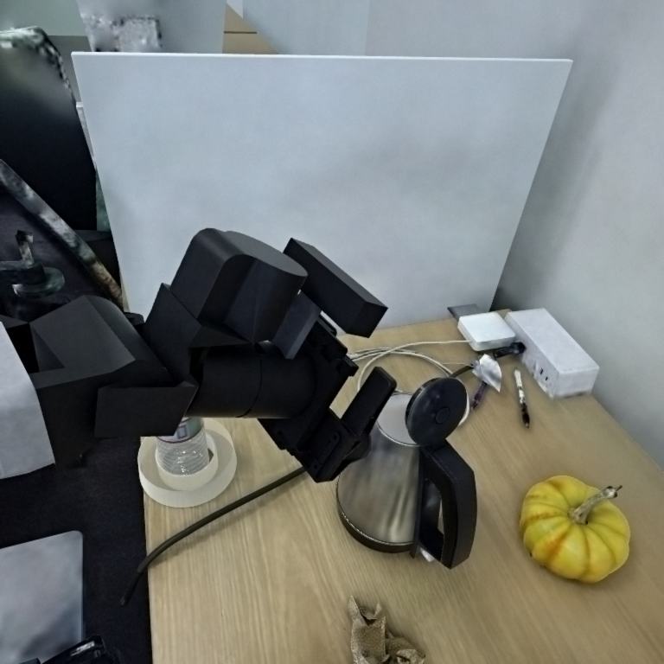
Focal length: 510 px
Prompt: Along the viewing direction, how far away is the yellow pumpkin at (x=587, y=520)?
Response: Close to 62.7 cm.

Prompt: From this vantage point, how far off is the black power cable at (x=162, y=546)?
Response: Depth: 60.5 cm.

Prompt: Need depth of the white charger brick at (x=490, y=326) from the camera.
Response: Around 95.6 cm.

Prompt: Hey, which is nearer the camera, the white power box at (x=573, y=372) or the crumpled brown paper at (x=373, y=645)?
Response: The nearer one is the crumpled brown paper.

